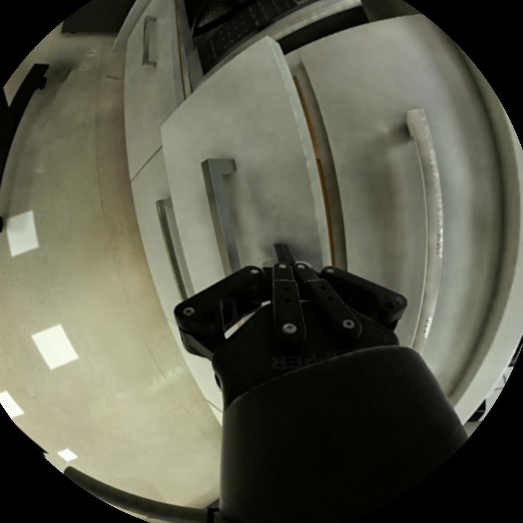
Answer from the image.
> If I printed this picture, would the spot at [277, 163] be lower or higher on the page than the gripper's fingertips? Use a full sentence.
In the picture, the spot at [277, 163] appears higher than the gripper's fingertips.
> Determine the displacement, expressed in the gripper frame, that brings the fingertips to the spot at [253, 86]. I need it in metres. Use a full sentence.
For the jaws to reach the spot at [253, 86], they need to travel 0.021 metres left, 0.149 metres up and 0.032 metres forward.
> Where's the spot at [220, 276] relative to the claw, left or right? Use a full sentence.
From the hand's current position, the spot at [220, 276] is to the left.
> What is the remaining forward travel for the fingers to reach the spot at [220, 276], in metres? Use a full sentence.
The fingertips would come level with the spot at [220, 276] after a forward move of 0.059 metres.
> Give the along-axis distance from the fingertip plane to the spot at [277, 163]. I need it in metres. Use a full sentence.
The forward offset of the spot at [277, 163] from the gripper's fingertips along the tool axis is 0.012 metres.
